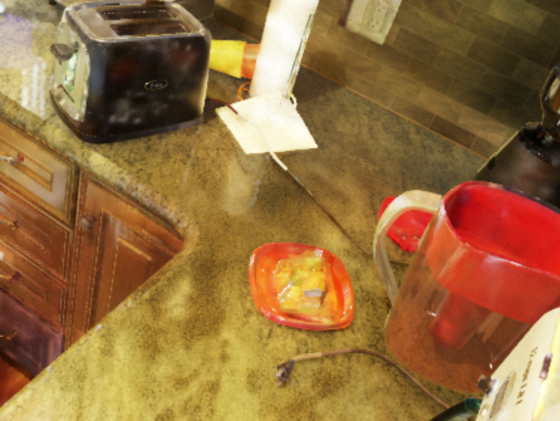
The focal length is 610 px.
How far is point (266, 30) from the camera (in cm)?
116.7
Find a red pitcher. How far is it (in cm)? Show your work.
Location: (476, 233)
Opposite edges: (386, 345), (539, 200)
Apparent span = sqrt((539 - 386)^2 + (345 - 200)^2) = 211 px
Physical span ≈ 28.2 cm
Distance from the camera = focal length * physical span / apparent span = 610 * 28.2 / 211 = 81.5 cm
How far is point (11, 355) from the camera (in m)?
1.531
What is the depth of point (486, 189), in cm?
79.7
